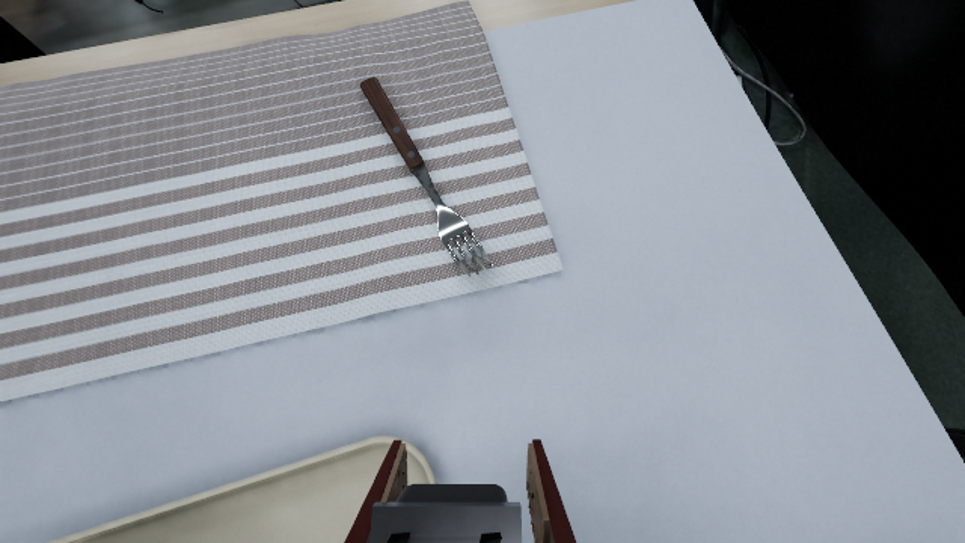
wrist-cam vertical offset from the tool axis to the fork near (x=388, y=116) (centimeters): up: 18
wrist-cam vertical offset from the tool axis to pixel (x=73, y=180) (centimeters): up: 13
wrist-cam vertical offset from the tool axis to pixel (x=208, y=468) (centimeters): down: 6
hand lateral shift for the fork (centimeters): left: 7
distance from fingertips to pixel (x=614, y=371) (centimeters): 13
